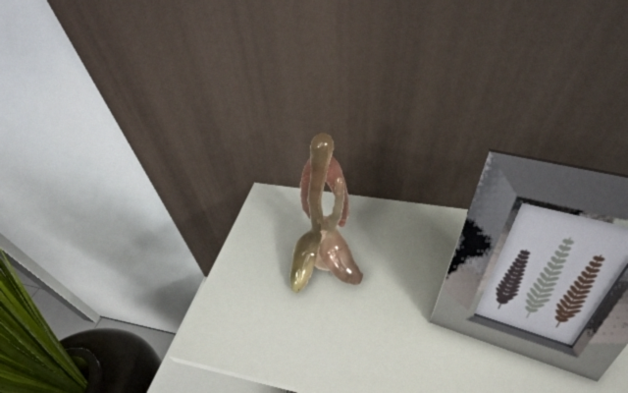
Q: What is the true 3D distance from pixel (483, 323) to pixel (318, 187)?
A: Roughly 23.8 cm in a straight line.
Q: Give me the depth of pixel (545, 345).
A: It's about 35.7 cm away.
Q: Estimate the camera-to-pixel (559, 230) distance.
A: That's 30.8 cm.
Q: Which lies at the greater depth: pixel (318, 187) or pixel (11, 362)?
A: Pixel (11, 362).
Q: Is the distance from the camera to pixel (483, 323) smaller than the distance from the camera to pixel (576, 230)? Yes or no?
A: No.
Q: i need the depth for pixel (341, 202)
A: Looks like 38.2 cm.
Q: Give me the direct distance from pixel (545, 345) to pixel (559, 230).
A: That's roughly 13.7 cm.
